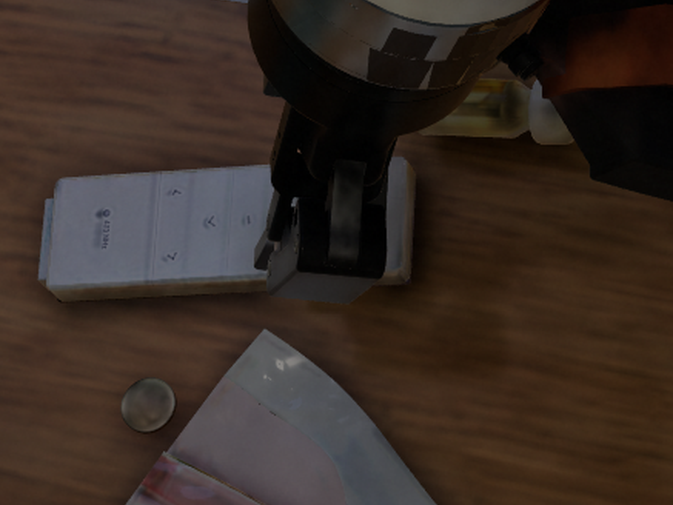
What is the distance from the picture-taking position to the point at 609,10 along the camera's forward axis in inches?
41.81

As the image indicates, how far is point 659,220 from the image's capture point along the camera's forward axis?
48.95 inches

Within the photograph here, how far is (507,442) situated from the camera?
1230 millimetres

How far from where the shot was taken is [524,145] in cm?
126.9

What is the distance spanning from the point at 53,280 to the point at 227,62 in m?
0.103

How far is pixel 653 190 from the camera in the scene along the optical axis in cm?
106.8

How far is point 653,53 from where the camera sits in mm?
1054

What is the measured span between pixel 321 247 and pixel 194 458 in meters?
0.169

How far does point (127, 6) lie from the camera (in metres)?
1.336

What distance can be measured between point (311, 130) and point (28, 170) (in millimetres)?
230

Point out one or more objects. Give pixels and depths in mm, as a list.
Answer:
- small round disc (151, 407): 1270 mm

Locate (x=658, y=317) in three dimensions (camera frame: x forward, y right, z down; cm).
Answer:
(123.1, 10.7, 2.2)

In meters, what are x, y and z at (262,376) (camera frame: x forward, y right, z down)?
(1.253, -0.025, 0.042)

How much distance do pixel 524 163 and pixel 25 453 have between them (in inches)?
7.91

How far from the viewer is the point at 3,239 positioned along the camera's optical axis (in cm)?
131.5
